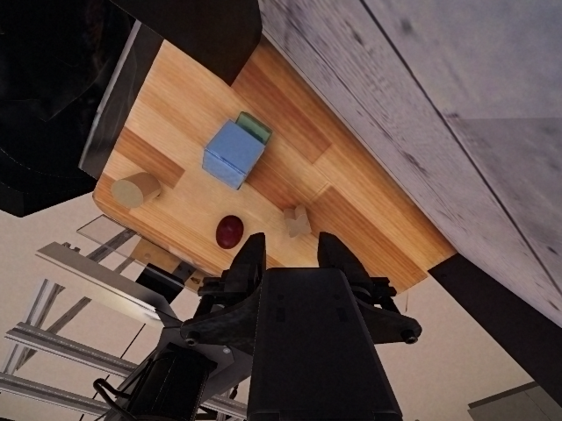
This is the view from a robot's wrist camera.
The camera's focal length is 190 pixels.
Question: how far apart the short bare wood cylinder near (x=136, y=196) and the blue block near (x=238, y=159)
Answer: Roughly 12.6 cm

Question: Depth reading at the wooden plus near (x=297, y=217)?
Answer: Roughly 19.4 cm

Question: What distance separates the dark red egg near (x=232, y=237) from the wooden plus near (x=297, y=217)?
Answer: Roughly 8.0 cm

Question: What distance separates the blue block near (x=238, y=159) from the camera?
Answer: Roughly 11.8 cm

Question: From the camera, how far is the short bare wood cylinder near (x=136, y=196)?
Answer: Roughly 17.6 cm

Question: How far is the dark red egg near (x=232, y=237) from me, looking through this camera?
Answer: Roughly 21.4 cm

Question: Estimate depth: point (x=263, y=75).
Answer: Roughly 16.0 cm

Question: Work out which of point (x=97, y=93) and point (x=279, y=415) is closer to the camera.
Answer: Point (x=279, y=415)

